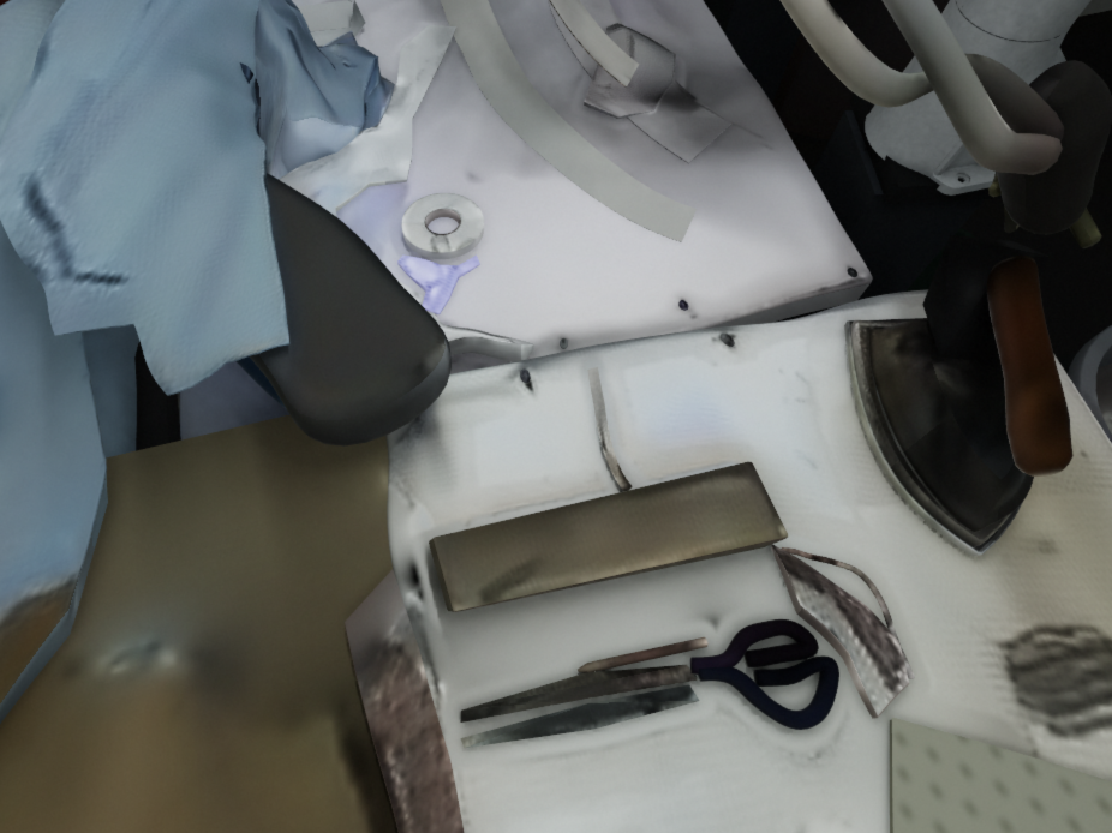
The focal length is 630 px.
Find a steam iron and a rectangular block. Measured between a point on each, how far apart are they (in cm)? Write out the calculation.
Steam iron: at (949, 423), depth ≈ 51.1 cm
Rectangular block: at (727, 503), depth ≈ 50.2 cm
Offset in the image plane ≈ 19.4 cm
Depth offset = 51.1 − 50.2 = 0.9 cm
Straight-line distance = √(offset in the image plane² + depth offset²) = √(19.4² + 0.9²) = 19.4 cm
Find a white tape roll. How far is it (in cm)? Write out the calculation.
Pixel: (472, 216)
Edges: (402, 226), (483, 226)
Size in the image = 483 − 402 = 81 px
Actual size ≈ 9.1 cm
Distance = focal length × actual size ÷ size in the image = 630 × 9.1 ÷ 81 = 70.8 cm
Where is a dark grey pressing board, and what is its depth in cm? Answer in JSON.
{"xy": [354, 361], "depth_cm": 45.5}
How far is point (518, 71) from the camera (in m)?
0.82
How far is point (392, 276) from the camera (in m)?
0.50
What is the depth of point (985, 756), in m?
0.46
